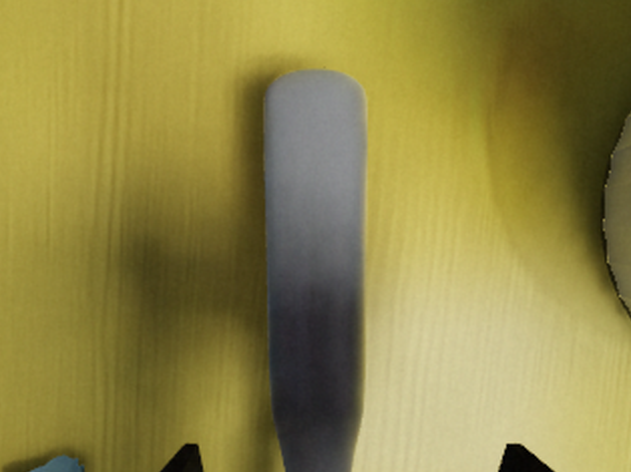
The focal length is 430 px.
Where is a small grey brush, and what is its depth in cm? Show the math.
Position in the image: (318, 394)
Edge pixels: (269, 362), (365, 362)
Size in pixels = 365 - 269 = 96 px
Real size ≈ 3.4 cm
Depth = focal length × real size / size in pixels = 430 × 3.4 / 96 = 15.2 cm
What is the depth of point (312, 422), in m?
0.146
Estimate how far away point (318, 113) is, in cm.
13.9
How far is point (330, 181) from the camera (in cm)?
14.1
